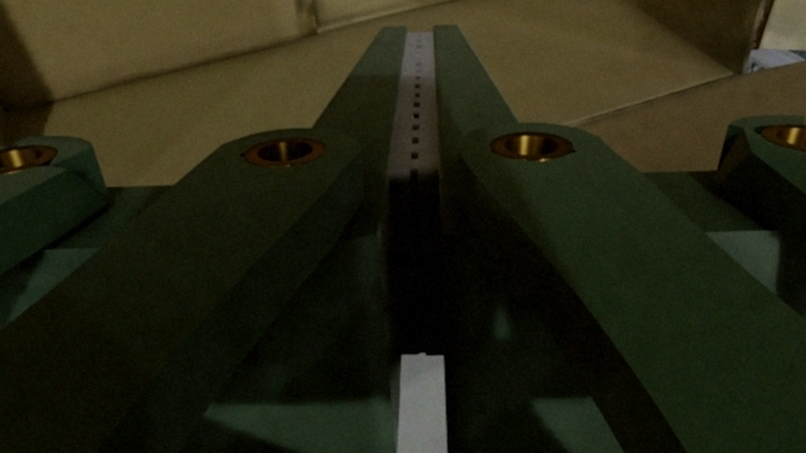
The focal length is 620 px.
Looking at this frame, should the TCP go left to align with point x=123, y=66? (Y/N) Y
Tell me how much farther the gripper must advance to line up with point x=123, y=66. 22.5 cm
